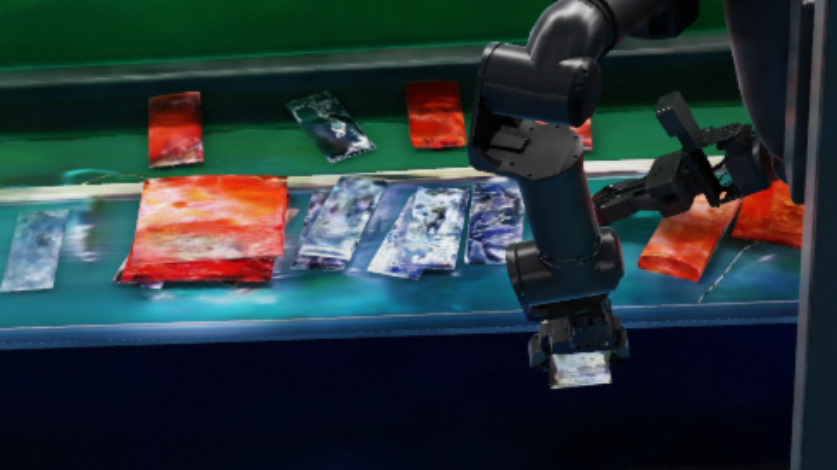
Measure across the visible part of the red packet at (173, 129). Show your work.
Actual size ≈ 8.7 cm
Edges: (148, 131), (201, 128)
Apparent size = √((201 - 148)² + (131 - 128)²) = 53 px
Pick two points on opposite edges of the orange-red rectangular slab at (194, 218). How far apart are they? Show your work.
Actual size ≈ 22.4 cm
Edges: (138, 222), (286, 214)
Apparent size = √((286 - 138)² + (222 - 214)²) = 148 px
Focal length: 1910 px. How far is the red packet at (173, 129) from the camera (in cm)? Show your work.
Distance from the camera = focal length × actual size / apparent size = 1910 × 8.7 / 53 = 313.5 cm
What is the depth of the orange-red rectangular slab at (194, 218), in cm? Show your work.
Distance from the camera = focal length × actual size / apparent size = 1910 × 22.4 / 148 = 289.1 cm
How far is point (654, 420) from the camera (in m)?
3.472
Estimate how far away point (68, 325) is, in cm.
273.7
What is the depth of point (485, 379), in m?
3.615
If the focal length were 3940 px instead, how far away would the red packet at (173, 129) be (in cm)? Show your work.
Distance from the camera = focal length × actual size / apparent size = 3940 × 8.7 / 53 = 646.8 cm
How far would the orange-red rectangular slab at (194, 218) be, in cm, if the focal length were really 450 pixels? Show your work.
Distance from the camera = focal length × actual size / apparent size = 450 × 22.4 / 148 = 68.1 cm
